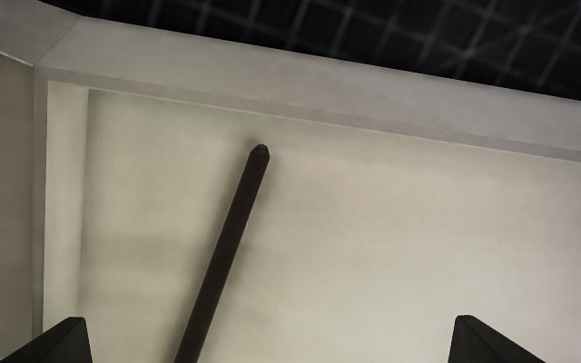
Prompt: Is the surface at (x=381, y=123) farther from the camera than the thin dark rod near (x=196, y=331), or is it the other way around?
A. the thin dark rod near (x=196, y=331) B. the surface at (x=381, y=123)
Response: A

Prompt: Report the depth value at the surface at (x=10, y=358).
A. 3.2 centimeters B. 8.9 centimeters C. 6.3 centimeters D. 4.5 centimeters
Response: B

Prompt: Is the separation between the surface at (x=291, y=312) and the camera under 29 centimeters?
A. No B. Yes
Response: B

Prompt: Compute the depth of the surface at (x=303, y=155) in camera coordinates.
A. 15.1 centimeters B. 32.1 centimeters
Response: A

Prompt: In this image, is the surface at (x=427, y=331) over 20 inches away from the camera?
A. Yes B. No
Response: B

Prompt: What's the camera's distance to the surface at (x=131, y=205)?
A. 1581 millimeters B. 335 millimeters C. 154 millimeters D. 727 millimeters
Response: C

